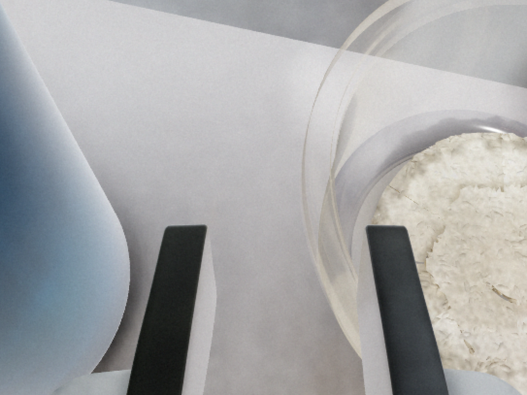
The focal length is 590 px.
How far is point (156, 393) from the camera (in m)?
0.076
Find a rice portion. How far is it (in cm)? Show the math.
Position in the image: (438, 179)
Edges: (407, 162), (460, 195)
Apparent span = sqrt((460 - 407)**2 + (195 - 162)**2) = 62 px
True span ~ 2.2 cm
Distance = focal length * true span / apparent span = 590 * 2.2 / 62 = 20.9 cm
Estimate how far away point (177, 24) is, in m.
0.247
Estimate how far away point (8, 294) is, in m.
0.105
